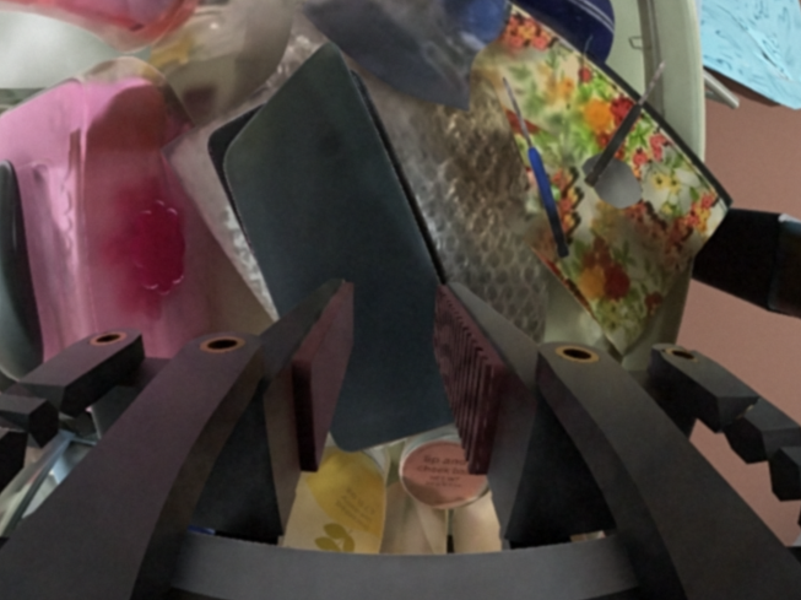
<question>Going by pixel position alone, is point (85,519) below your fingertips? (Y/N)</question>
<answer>Y</answer>
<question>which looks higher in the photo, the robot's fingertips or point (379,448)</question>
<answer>the robot's fingertips</answer>
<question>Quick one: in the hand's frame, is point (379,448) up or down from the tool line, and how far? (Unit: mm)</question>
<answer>down by 81 mm</answer>
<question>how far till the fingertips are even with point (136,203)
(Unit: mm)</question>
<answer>35 mm</answer>
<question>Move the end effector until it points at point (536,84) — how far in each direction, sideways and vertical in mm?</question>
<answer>right by 61 mm, then up by 93 mm</answer>
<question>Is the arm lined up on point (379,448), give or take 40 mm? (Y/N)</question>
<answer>N</answer>
